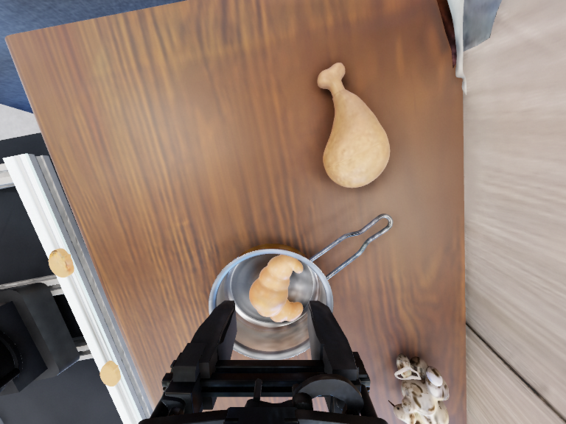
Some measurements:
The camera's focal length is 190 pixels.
How far ahead of your fingertips is the brown toy chicken drumstick located at (352, 143), counting only the way the gripper faces? Give it in cm.
1.0

How far ahead of your fingertips is the croissant located at (268, 291), counting only the way the gripper faces? Give it in cm.
1.7

How far ahead of your fingertips is the spotted white toy located at (422, 395), counting only the way the gripper faces? Give it in cm.
1.6

How far ahead of your fingertips is point (474, 263), counting only the way the gripper faces? Give it in cm.
4.2

How far ahead of your fingertips is point (279, 238), counting only the way the gripper faces? Give it in cm.
4.5

